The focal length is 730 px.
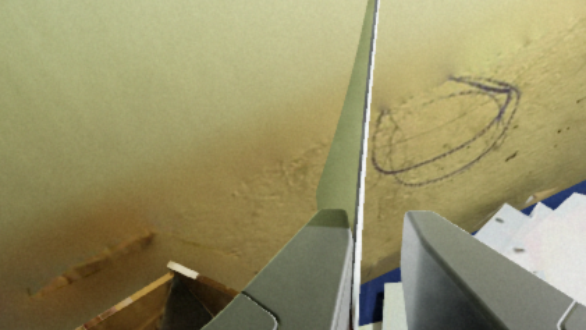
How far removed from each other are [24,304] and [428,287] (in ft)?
1.244

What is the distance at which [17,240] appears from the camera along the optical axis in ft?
1.261

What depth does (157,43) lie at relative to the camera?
332 mm

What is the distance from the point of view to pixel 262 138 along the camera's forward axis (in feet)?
1.313

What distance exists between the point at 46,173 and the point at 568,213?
352mm

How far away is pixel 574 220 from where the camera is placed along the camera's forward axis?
51.0 cm

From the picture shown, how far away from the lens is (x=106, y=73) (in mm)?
332

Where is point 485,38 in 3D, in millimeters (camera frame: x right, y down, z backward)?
(108, -71, -411)

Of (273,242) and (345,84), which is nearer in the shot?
(345,84)

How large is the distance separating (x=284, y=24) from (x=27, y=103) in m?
0.127

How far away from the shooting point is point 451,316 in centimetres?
8.3

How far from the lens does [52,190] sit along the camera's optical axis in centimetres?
36.9

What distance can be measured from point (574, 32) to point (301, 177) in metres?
0.183

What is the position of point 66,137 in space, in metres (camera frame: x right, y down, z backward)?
(-0.111, -0.014, -0.349)

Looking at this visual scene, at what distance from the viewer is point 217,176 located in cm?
40.8

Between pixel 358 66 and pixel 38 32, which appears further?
pixel 38 32

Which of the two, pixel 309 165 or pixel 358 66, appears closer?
pixel 358 66
